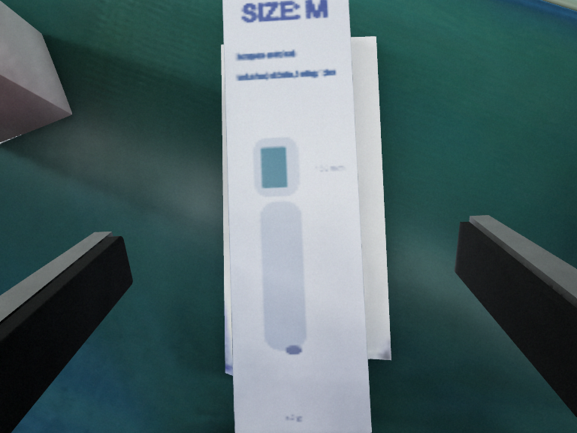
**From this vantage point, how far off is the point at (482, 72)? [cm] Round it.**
I'd say 19cm.

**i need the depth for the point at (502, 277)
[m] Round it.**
Close to 0.06m.

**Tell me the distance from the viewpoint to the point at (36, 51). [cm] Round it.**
It's roughly 18cm from the lens.

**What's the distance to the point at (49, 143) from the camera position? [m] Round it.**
Roughly 0.19m.

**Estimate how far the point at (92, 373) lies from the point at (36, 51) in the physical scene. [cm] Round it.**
approx 16cm

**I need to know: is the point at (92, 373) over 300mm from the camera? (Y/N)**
N

